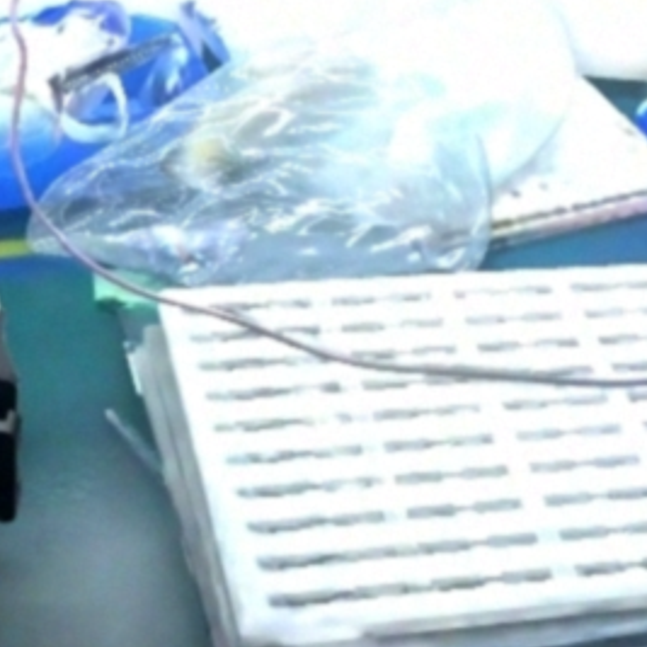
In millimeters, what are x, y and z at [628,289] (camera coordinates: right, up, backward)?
(172, 18, -848)

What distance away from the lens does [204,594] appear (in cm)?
67.2

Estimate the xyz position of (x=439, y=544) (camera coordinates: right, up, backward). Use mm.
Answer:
(54, -104, -689)

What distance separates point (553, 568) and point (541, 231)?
31.7 cm

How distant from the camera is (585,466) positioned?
73.8 centimetres

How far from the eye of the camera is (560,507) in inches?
28.13

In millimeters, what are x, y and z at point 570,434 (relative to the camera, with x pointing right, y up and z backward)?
(125, -57, -753)

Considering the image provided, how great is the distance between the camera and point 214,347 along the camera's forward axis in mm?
761

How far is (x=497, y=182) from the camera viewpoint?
37.18 inches

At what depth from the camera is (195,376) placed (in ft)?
2.44

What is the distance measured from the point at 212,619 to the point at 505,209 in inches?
15.39

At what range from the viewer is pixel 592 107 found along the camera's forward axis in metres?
1.05

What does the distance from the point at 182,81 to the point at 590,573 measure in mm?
436

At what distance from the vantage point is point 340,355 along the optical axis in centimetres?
75.9

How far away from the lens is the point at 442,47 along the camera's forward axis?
95.0 centimetres
